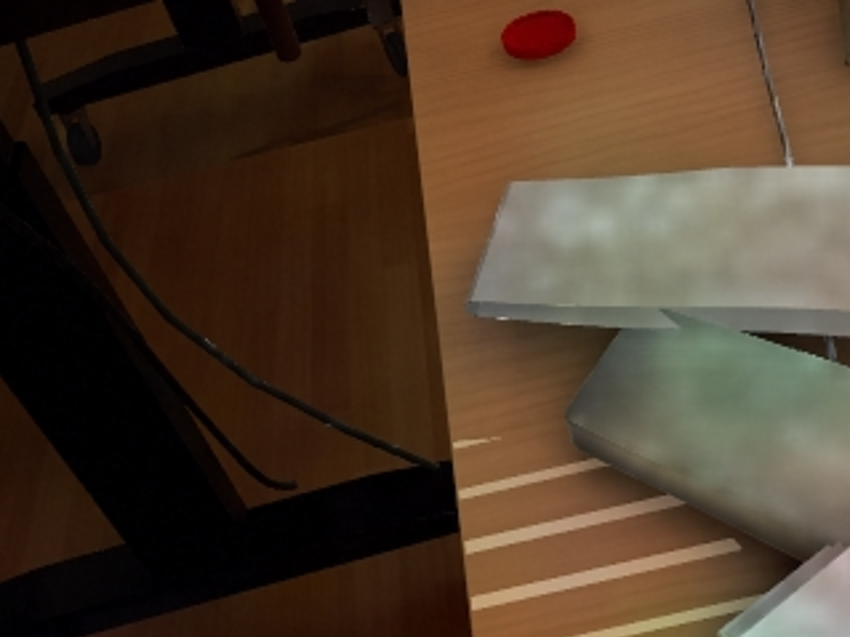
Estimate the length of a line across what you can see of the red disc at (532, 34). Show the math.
True span ~ 3.3 cm
Edges: (501, 34), (575, 34)
Span in pixels = 575 - 501 = 74 px
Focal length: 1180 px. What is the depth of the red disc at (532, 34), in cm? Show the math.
Depth = focal length * true span / span in pixels = 1180 * 3.3 / 74 = 52.6 cm
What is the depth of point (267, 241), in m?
1.758
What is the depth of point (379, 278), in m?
1.642
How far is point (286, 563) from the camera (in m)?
1.135
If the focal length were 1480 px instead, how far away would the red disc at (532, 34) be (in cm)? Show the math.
Depth = focal length * true span / span in pixels = 1480 * 3.3 / 74 = 66.0 cm
